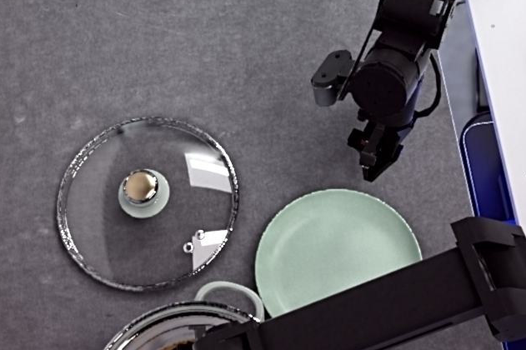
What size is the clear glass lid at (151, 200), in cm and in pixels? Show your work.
Real size ~ 23.7 cm
Edges: (82, 269), (214, 138)
Size in pixels = sqrt((214 - 82)**2 + (269 - 138)**2) = 186 px
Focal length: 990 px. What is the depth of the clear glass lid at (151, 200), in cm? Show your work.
Distance from the camera = focal length * real size / size in pixels = 990 * 23.7 / 186 = 126.1 cm
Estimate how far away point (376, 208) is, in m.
1.222
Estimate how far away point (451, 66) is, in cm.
215.8
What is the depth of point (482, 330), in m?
1.156
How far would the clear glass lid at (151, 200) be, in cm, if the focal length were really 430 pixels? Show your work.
Distance from the camera = focal length * real size / size in pixels = 430 * 23.7 / 186 = 54.8 cm
